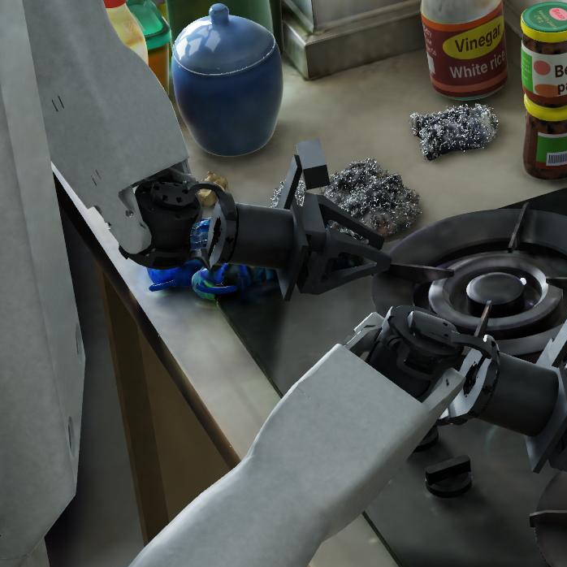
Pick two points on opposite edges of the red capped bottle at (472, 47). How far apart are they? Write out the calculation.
Actual span ≈ 8.9 cm
Endpoints: (426, 51), (505, 45)
Apparent span = √((505 - 426)² + (51 - 45)²) = 79 px
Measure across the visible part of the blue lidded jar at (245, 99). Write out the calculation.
Actual span ≈ 11.2 cm
Endpoints: (178, 108), (282, 95)
Apparent span = √((282 - 178)² + (108 - 95)²) = 105 px
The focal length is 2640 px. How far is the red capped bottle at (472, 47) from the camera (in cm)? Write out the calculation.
Distance from the camera = focal length × actual span / apparent span = 2640 × 8.9 / 79 = 297.4 cm
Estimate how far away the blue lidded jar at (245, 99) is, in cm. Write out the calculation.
Distance from the camera = focal length × actual span / apparent span = 2640 × 11.2 / 105 = 281.6 cm
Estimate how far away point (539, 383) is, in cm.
211.4
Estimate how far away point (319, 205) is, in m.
2.48
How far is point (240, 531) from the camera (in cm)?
194.5
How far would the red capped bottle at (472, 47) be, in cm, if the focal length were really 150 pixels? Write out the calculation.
Distance from the camera = focal length × actual span / apparent span = 150 × 8.9 / 79 = 16.9 cm
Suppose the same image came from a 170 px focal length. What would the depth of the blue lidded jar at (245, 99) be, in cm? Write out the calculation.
Distance from the camera = focal length × actual span / apparent span = 170 × 11.2 / 105 = 18.1 cm
